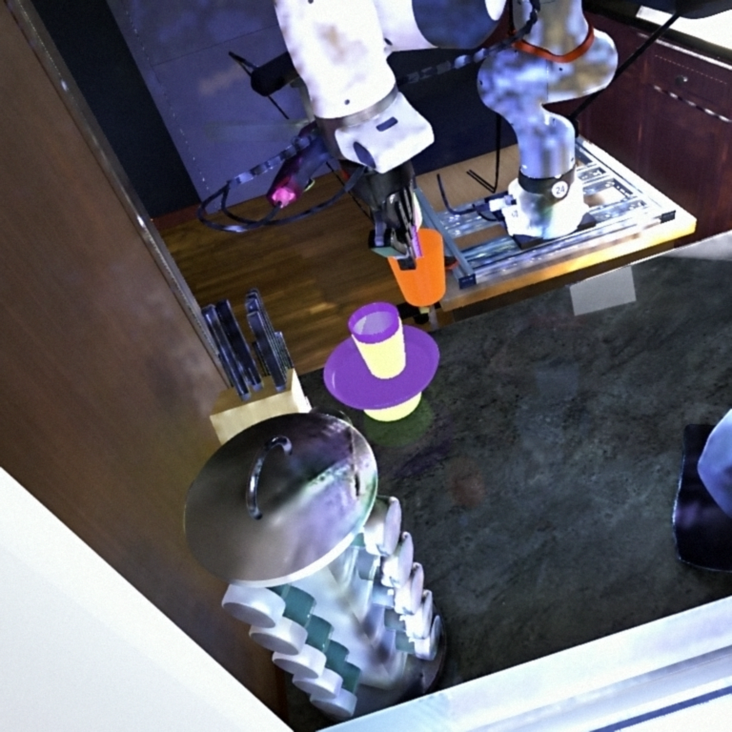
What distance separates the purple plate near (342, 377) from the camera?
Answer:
Approx. 942 mm
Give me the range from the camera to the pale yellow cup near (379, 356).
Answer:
Approx. 871 mm
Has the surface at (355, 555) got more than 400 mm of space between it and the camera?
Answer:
Yes
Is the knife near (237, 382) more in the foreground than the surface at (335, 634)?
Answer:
No
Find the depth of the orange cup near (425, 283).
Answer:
Approx. 766 mm
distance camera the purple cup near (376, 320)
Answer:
Approx. 911 mm
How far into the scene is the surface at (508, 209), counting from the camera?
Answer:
Approx. 1412 mm
